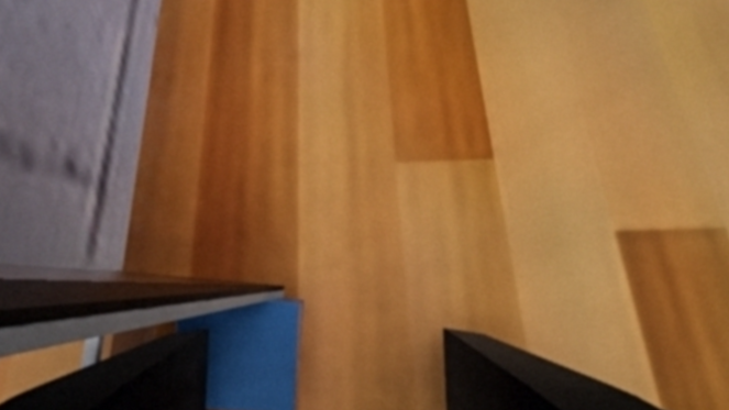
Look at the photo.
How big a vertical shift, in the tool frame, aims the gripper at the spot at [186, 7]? up by 118 mm
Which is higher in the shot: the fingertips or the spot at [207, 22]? the spot at [207, 22]
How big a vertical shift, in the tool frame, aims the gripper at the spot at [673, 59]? up by 91 mm
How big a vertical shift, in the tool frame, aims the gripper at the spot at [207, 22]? up by 111 mm
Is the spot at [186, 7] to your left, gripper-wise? yes
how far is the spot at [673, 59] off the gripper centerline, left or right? right by 115 mm
